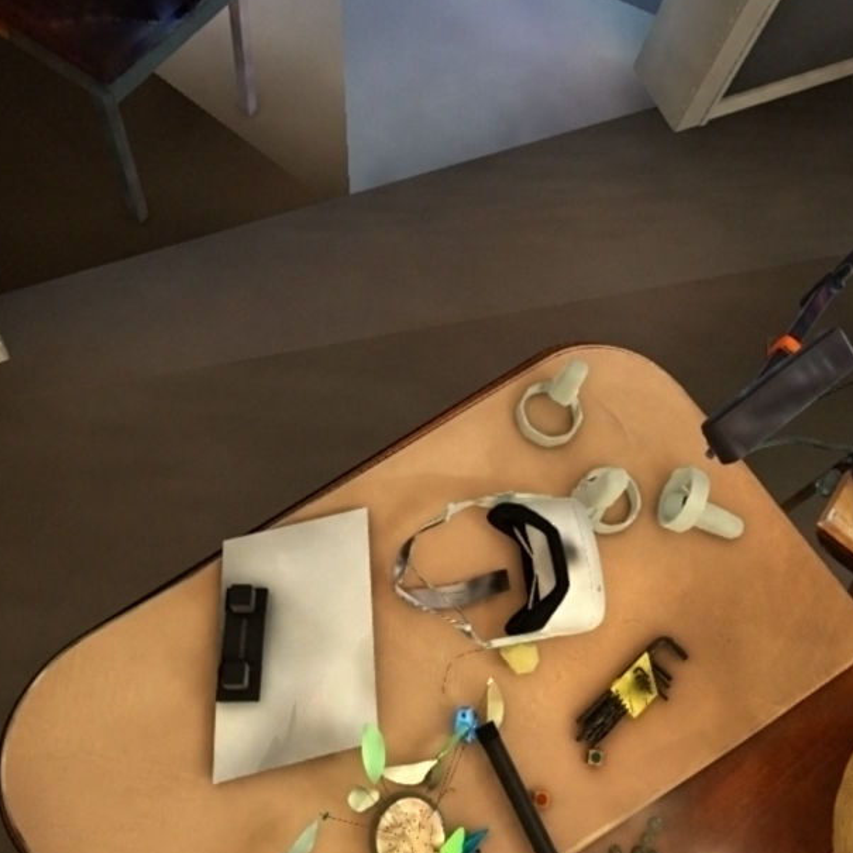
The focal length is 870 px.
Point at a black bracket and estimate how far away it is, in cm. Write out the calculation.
Position in the image: (236, 635)
Edges: (237, 703), (247, 583)
Span in the image = √((247 − 237)² + (703 − 583)²) = 120 px
Real span ≈ 13.7 cm
Distance from the camera = focal length × real span / span in the image = 870 × 13.7 / 120 = 99.3 cm
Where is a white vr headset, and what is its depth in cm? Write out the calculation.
Position in the image: (563, 523)
Edges: (483, 496), (508, 644)
Span in the image = √((508 − 483)² + (644 − 496)²) = 150 px
Real span ≈ 19.4 cm
Distance from the camera = focal length × real span / span in the image = 870 × 19.4 / 150 = 112.5 cm
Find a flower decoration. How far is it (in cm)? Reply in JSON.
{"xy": [395, 831], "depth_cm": 99.5}
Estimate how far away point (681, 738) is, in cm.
116.6
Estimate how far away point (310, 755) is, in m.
1.019
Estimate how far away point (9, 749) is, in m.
0.979
